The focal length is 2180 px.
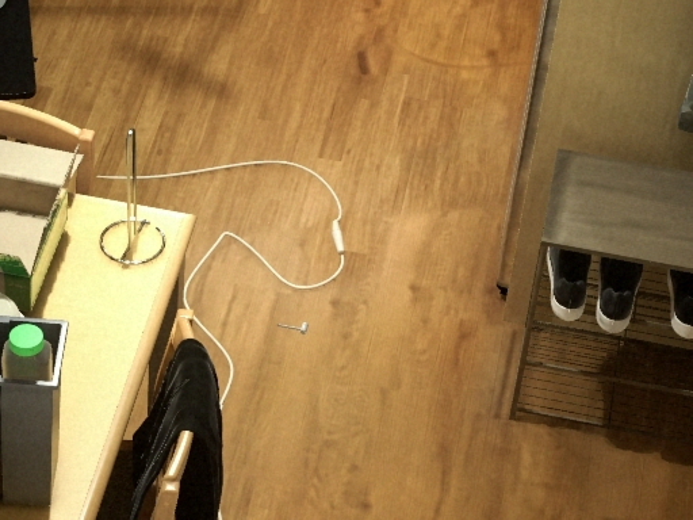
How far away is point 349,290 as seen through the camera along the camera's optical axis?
18.155 ft

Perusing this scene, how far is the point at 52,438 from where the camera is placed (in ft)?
12.614

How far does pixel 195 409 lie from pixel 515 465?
1340mm

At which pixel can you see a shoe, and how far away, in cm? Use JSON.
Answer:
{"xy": [619, 276], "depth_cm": 493.6}

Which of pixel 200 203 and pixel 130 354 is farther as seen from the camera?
pixel 200 203

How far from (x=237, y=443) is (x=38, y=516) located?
1.220 m

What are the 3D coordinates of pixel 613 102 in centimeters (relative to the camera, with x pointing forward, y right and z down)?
(496.0, 60.9, -35.9)

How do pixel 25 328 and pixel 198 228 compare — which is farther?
pixel 198 228

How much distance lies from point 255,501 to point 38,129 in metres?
1.031

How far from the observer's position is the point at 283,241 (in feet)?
18.511

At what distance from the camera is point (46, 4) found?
6.268 metres

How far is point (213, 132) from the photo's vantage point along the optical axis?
19.450 ft

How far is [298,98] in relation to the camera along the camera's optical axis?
6.058 m

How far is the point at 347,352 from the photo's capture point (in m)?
5.378

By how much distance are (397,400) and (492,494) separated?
35.7cm

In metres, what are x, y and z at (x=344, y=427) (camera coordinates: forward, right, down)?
(5.202, -0.005, 0.400)

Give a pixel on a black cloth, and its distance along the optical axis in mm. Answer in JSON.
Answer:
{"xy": [180, 405], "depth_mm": 4046}

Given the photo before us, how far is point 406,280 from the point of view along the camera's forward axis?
18.287 feet

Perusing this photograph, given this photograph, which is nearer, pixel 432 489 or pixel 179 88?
pixel 432 489
